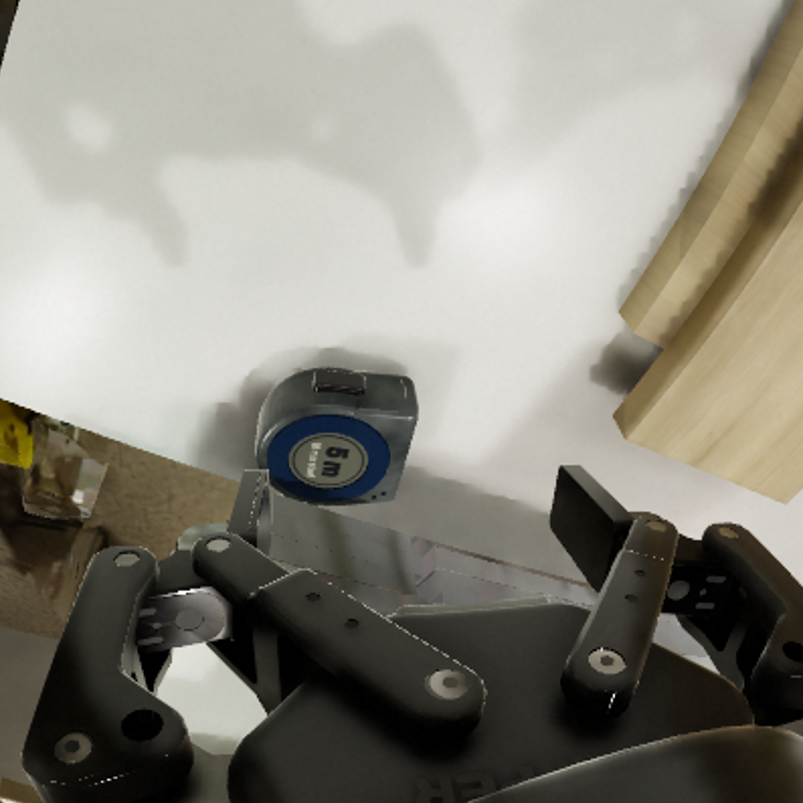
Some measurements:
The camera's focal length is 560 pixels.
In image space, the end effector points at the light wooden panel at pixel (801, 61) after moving up.
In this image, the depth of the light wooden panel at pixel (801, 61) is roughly 127mm.
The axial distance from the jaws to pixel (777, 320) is 32mm.
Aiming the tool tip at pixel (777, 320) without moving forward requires 171mm right and 53mm up.
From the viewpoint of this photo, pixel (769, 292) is 177mm away.
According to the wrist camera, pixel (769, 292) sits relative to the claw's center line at 65mm up.
